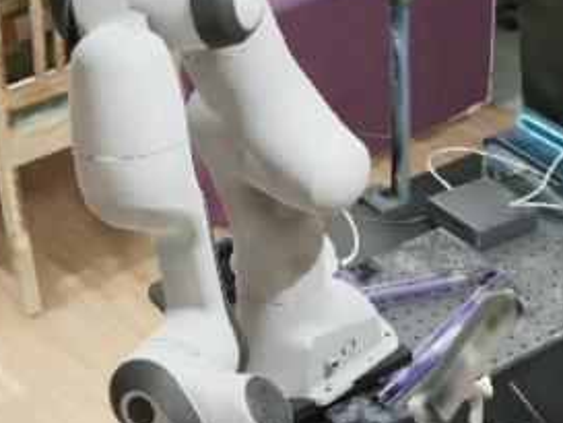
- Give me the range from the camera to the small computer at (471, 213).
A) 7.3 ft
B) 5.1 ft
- A
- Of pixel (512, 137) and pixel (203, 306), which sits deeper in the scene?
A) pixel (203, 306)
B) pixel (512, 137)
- B
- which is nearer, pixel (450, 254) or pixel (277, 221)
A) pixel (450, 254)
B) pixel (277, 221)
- B
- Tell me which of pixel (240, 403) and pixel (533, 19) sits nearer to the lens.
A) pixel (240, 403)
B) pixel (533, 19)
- A
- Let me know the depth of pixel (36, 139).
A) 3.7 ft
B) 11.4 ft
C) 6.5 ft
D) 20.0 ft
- B
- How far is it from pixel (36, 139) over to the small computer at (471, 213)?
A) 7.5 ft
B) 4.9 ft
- B
